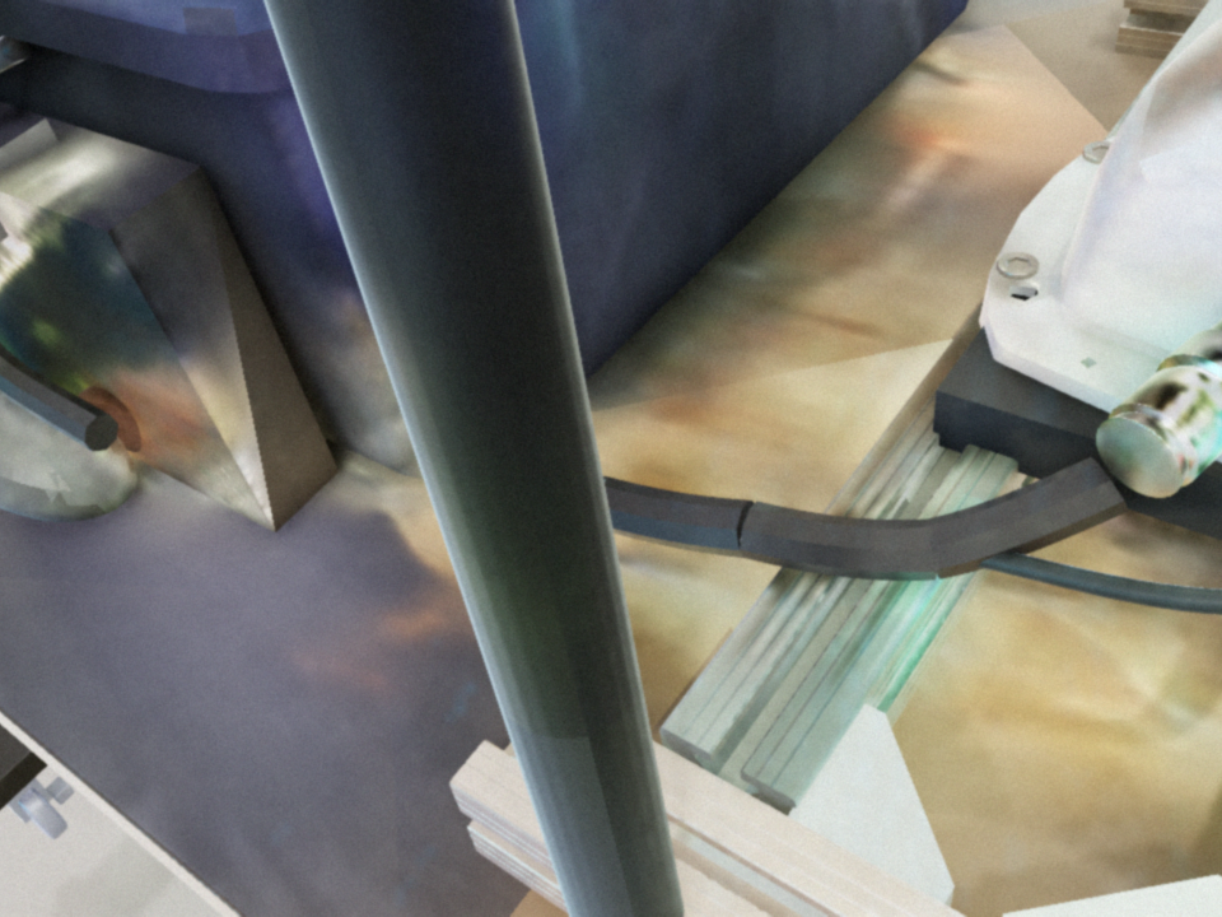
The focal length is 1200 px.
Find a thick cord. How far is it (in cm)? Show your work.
Location: (700, 531)
Edge pixels: (617, 534), (1119, 514)
Span in pixels = sqrt((1119 - 617)^2 + (534 - 514)^2) = 502 px
Physical span: about 12.9 cm
Depth = focal length * physical span / span in pixels = 1200 * 12.9 / 502 = 30.8 cm
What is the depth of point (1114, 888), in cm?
29.2
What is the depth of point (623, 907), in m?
0.245
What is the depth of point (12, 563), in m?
0.443
